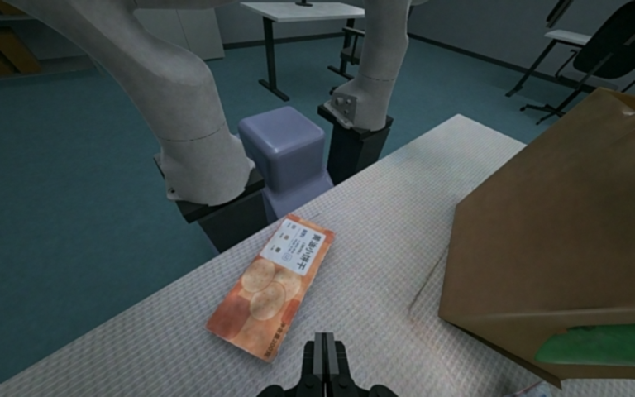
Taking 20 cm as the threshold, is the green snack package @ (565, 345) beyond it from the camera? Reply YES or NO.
YES
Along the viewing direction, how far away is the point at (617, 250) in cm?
17.5 cm
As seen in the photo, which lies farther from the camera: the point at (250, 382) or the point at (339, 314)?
the point at (339, 314)
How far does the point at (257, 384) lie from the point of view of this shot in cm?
25.3 cm
